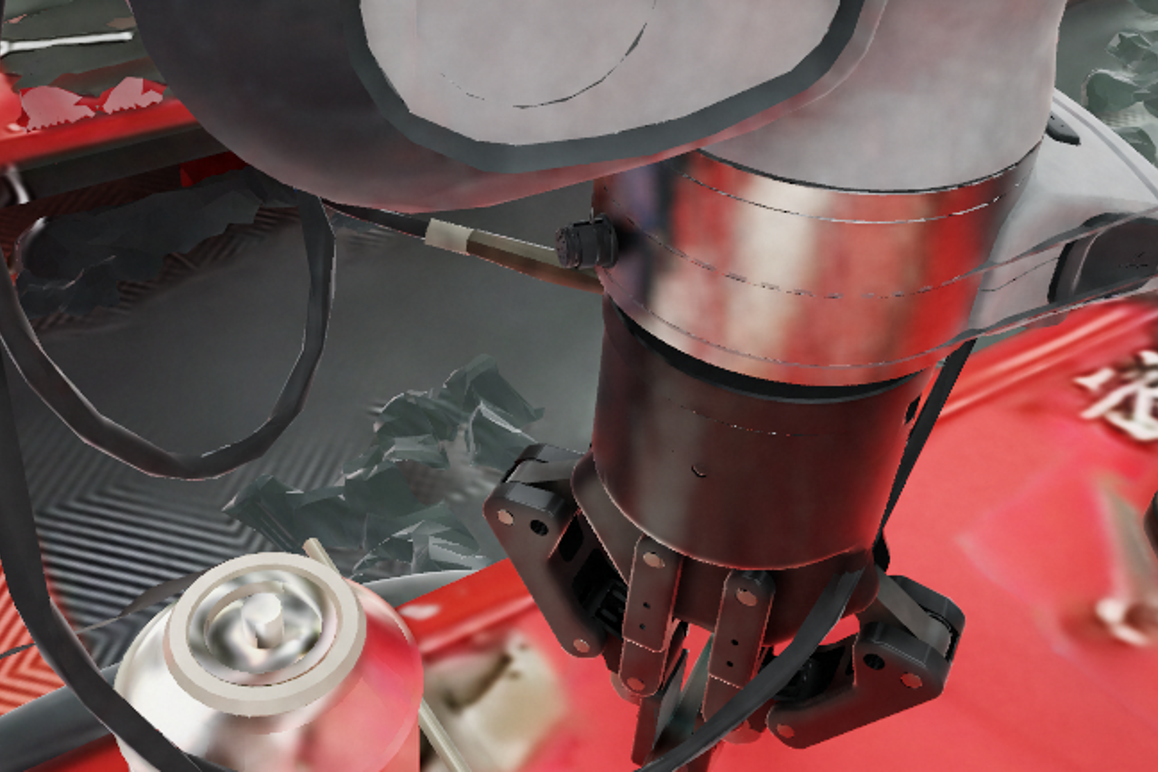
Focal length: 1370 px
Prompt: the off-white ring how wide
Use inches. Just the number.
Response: 1.6

